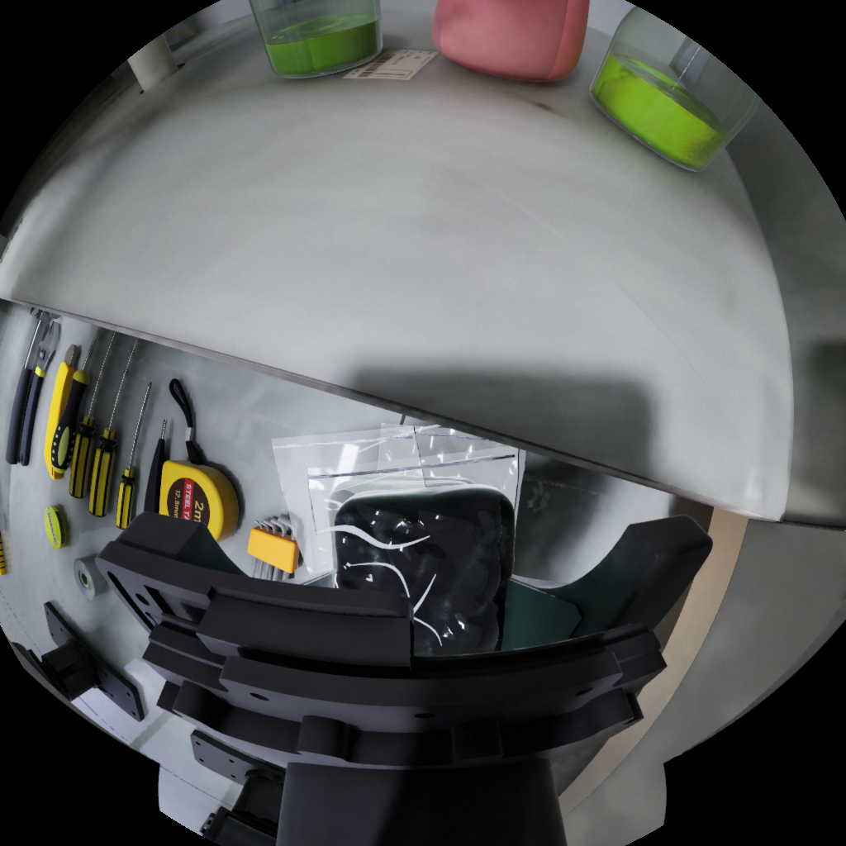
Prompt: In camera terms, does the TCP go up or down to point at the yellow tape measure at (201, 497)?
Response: up

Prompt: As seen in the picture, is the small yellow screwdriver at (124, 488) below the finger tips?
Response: no

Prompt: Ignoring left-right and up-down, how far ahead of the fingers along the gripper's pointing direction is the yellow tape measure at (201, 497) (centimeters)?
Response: 3.3 centimeters

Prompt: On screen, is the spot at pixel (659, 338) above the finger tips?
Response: yes

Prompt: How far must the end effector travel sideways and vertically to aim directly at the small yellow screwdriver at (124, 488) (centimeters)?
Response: 23.4 centimeters to the left and 1.2 centimeters up

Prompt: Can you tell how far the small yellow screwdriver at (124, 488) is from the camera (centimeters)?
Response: 17.7 centimeters

